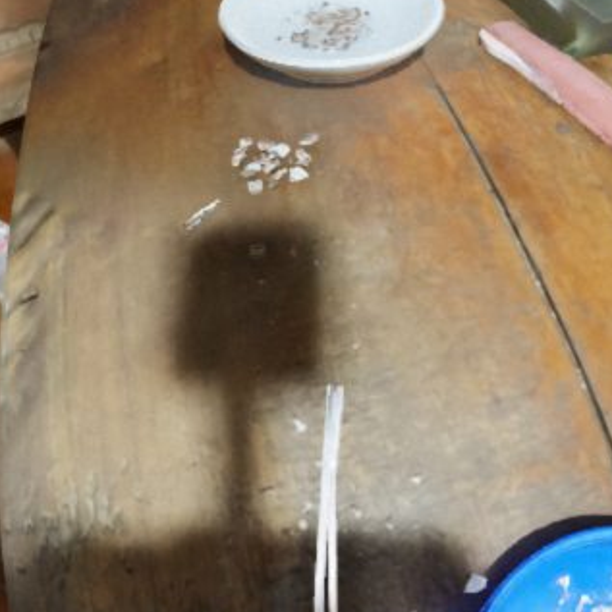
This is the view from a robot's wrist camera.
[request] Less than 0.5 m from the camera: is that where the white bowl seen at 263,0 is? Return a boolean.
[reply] True
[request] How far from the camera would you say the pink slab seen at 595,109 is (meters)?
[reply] 0.208
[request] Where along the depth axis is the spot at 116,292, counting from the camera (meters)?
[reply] 0.188
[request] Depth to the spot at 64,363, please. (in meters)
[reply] 0.176
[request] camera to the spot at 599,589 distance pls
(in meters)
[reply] 0.126
